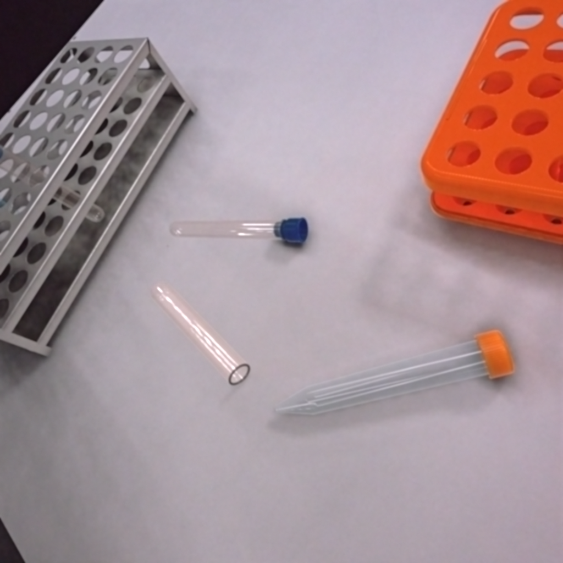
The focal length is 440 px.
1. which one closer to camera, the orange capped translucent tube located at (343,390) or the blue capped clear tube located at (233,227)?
the orange capped translucent tube
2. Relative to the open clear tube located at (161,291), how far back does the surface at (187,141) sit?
around 86 mm
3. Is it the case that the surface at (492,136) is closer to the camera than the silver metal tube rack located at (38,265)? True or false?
true
